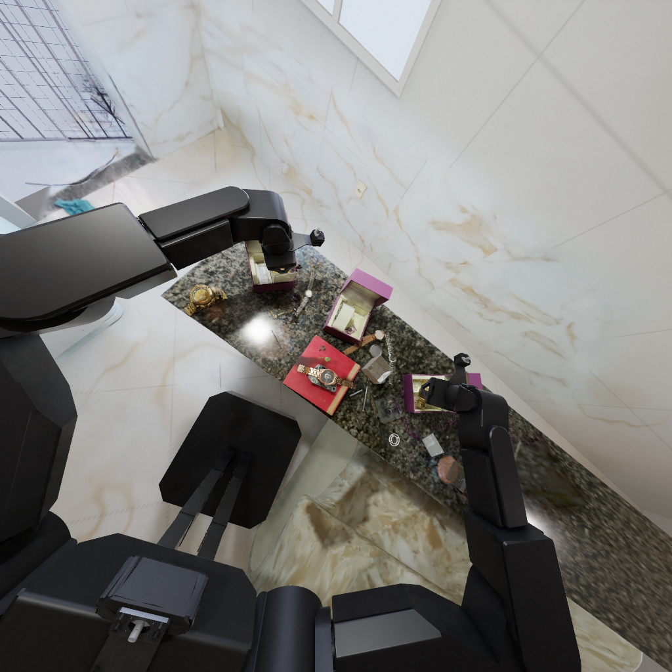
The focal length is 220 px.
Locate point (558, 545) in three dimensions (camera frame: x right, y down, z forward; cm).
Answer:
(72.5, 68.2, 70.3)

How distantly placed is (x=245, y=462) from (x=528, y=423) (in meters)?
1.271

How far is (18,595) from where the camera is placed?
226 millimetres

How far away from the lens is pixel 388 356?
68.7 cm

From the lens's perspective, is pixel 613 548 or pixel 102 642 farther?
pixel 613 548

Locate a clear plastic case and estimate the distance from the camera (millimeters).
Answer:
[379,371], 665 millimeters

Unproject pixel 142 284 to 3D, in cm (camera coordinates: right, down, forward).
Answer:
(-26.1, -6.9, 29.1)

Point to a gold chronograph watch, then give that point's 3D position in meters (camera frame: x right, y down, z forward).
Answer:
(213, 293), at (-0.299, -0.104, 0.527)

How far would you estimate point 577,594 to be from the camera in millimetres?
684

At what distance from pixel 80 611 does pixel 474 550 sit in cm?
53.9

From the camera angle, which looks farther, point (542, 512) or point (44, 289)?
point (542, 512)

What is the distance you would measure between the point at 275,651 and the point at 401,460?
0.439m

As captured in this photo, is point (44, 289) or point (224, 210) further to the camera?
point (224, 210)

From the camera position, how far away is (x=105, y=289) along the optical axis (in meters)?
0.251

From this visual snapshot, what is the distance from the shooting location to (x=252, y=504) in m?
1.228

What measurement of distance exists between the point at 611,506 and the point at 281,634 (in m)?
1.225

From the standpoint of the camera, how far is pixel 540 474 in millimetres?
744

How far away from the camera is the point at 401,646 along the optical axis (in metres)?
0.294

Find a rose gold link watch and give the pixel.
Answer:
[333, 379]

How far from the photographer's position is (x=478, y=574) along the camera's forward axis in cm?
37.3

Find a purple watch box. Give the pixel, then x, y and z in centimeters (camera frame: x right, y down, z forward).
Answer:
(375, 291), at (10.0, -11.1, 54.1)
